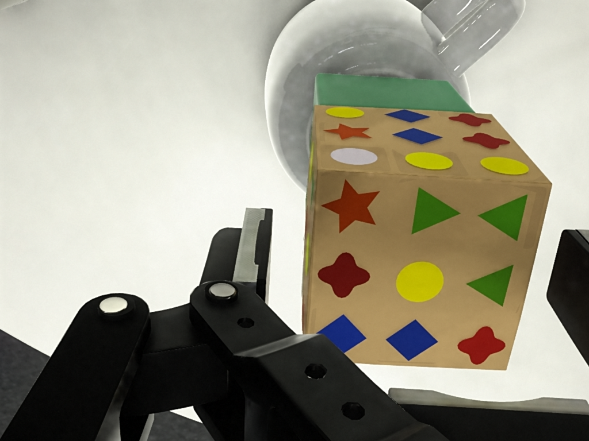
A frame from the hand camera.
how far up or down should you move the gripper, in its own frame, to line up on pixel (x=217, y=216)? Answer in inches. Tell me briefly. You'd move 3.1 inches down.
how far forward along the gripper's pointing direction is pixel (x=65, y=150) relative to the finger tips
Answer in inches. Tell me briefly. Roughly 7.1 inches.
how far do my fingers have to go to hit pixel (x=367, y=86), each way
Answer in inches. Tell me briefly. 0.2 inches left, 1.0 inches up and 2.6 inches forward, gripper frame.
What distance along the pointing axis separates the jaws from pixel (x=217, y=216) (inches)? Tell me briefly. 7.1 inches or so.
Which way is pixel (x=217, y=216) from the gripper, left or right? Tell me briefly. Left, as far as I can tell.
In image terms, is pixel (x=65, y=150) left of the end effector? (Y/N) Y
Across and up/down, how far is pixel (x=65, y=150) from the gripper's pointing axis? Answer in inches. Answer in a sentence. It's 6.2 inches left and 1.6 inches down in the gripper's frame.
